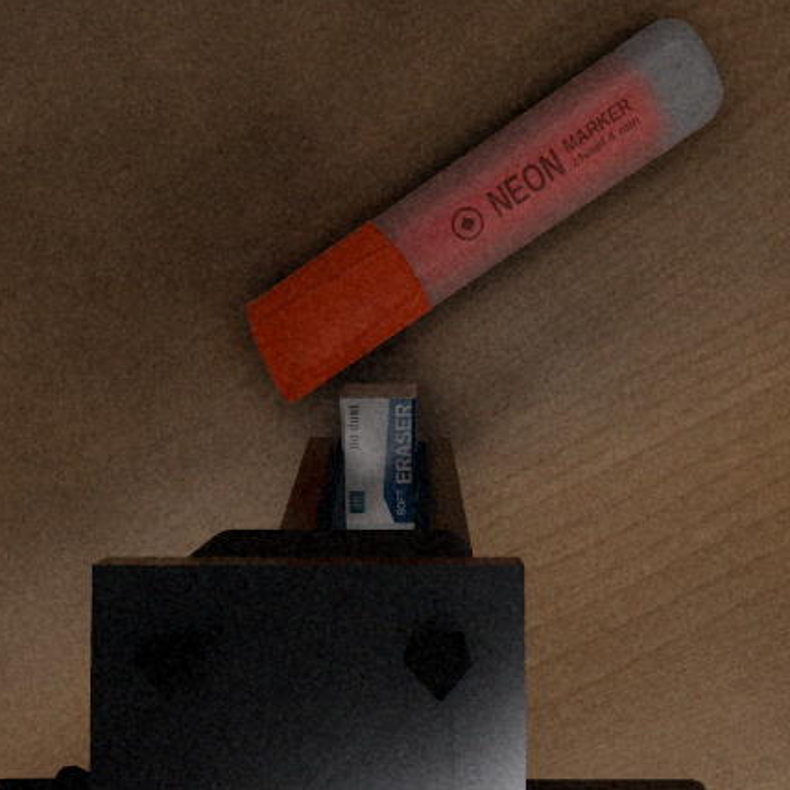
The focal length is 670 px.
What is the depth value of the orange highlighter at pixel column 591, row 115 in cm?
13.8 cm
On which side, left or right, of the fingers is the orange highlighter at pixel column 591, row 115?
right
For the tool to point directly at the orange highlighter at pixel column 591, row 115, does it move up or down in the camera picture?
up
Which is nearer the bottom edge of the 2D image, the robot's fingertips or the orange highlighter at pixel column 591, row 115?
the robot's fingertips
